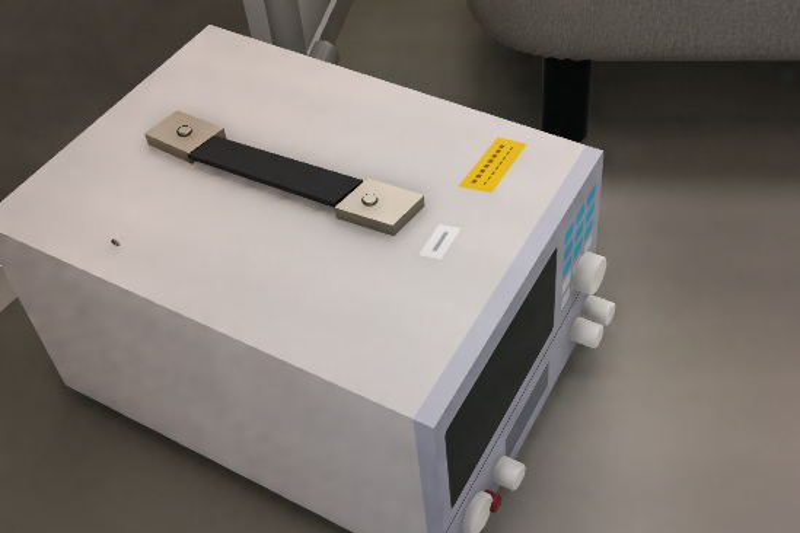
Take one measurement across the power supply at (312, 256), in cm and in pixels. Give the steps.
Actual span ~ 35.5 cm
Opposite edges: (78, 136), (555, 381)
Span in pixels = sqrt((555 - 78)**2 + (381 - 136)**2) = 536 px
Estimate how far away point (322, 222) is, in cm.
59.6
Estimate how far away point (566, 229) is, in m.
0.605
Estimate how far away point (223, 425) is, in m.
0.625
